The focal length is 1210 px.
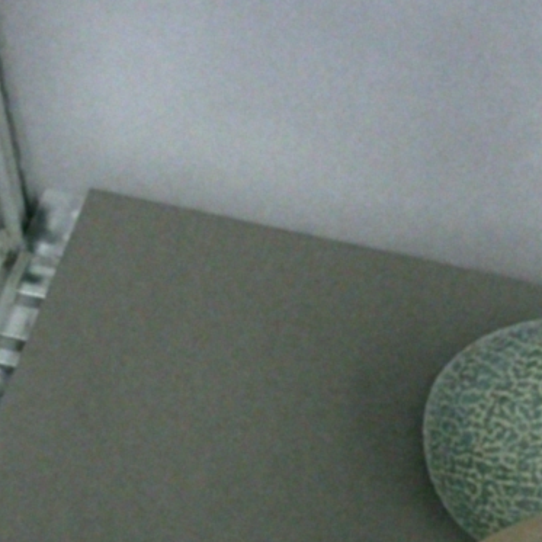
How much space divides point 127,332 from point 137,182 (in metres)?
0.098

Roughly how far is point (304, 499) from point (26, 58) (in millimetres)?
274

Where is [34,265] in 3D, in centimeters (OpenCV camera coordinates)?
(-13.8, -0.4, 70.0)

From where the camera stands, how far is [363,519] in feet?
1.975

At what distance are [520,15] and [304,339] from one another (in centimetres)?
20.9

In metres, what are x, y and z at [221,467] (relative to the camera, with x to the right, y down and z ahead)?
(-0.025, 0.100, 0.615)

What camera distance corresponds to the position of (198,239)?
0.700 m

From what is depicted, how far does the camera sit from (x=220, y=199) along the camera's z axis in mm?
704

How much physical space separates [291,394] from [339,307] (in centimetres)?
6.3

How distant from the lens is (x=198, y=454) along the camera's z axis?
0.619m

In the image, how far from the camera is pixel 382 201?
2.203 ft

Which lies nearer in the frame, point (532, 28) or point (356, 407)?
point (532, 28)

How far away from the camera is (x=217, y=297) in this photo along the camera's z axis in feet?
2.221

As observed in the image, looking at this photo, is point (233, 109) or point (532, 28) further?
point (233, 109)

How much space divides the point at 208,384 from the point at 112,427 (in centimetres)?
5.7

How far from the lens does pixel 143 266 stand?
687 mm

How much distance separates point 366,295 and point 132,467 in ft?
0.544

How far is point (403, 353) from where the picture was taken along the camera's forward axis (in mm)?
660

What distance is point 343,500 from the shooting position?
1.993 feet

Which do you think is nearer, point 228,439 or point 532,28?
point 532,28

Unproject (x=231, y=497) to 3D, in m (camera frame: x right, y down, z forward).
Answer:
(-0.020, 0.114, 0.606)
